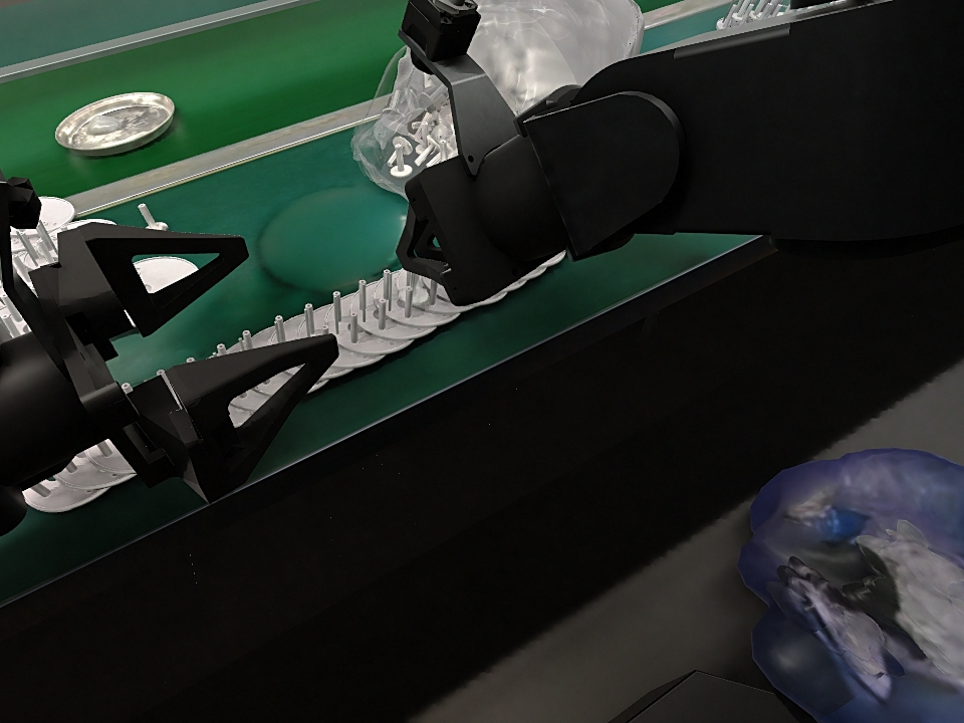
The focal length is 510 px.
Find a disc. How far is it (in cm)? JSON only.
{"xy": [400, 316], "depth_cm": 35.2}
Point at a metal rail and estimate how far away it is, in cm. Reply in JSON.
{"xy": [302, 134], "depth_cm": 54.6}
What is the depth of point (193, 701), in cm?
87.4
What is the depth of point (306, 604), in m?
0.958
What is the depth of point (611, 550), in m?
0.974
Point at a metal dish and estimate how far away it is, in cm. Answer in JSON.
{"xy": [124, 113], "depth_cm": 62.1}
